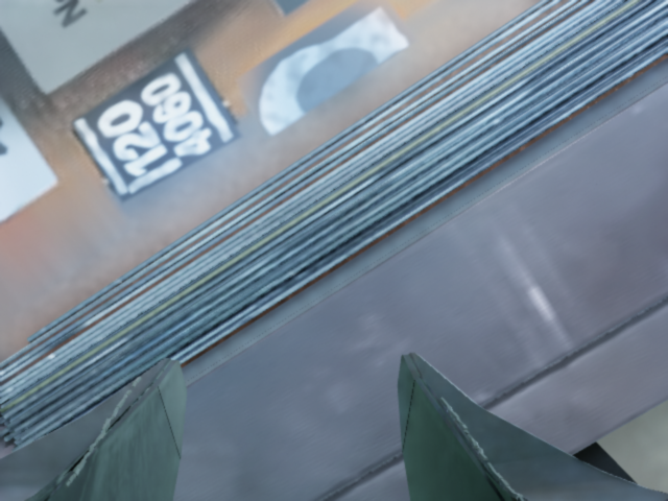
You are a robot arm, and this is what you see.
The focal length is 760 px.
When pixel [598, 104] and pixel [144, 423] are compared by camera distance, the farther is pixel [598, 104].
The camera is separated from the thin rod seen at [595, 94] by 31.1 cm.
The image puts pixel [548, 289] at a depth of 27.4 cm.
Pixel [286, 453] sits 28.0 cm from the camera.
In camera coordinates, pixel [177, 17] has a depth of 31.0 cm.
